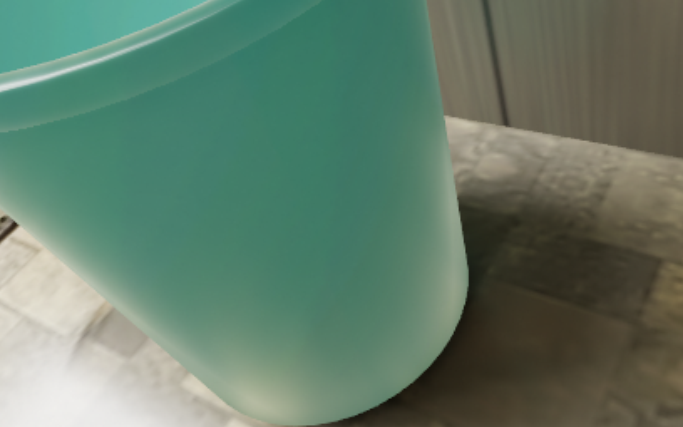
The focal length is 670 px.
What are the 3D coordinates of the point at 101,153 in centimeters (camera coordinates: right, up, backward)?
(-7.0, 1.8, -20.4)

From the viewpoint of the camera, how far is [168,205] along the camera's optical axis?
0.729ft

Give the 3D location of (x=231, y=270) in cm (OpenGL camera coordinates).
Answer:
(-4.0, -2.1, -25.1)

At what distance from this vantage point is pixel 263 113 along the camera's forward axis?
0.680ft

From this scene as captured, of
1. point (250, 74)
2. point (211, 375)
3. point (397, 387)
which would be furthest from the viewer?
point (397, 387)

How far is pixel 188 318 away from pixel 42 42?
0.165 meters

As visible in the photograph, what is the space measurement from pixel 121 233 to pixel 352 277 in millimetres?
91

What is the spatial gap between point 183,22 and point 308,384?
199 mm

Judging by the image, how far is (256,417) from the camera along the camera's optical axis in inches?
14.49

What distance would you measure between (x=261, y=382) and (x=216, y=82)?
0.566 ft

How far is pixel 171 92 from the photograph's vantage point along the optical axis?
7.55 inches

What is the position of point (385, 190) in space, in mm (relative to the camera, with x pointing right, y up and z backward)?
(17, 9, -262)

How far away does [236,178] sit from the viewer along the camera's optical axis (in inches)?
8.65

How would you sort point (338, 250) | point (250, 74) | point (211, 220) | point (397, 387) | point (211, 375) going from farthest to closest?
1. point (397, 387)
2. point (211, 375)
3. point (338, 250)
4. point (211, 220)
5. point (250, 74)

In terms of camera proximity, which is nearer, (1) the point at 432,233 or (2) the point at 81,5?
(1) the point at 432,233

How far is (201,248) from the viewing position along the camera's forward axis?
0.240 meters

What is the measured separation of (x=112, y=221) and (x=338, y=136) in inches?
3.13

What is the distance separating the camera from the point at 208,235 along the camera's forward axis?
0.236 metres

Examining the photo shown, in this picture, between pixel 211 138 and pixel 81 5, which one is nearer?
pixel 211 138

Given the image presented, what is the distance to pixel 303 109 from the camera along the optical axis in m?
0.214

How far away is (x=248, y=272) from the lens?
0.254 m

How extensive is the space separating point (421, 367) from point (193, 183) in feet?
0.616
